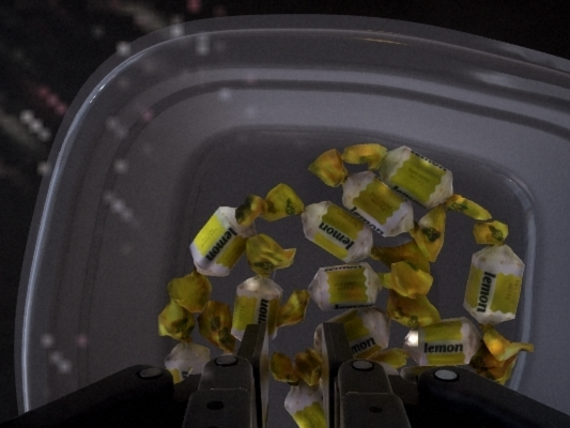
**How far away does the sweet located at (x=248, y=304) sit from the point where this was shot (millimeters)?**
174 millimeters

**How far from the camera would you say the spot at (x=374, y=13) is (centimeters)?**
17.5 centimeters

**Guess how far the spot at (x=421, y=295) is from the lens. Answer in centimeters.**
16.2 centimeters

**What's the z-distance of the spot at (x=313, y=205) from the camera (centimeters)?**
17.2 centimeters

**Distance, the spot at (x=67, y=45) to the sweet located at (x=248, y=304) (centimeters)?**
11.5 centimeters

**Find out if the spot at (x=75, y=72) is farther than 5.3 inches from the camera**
yes

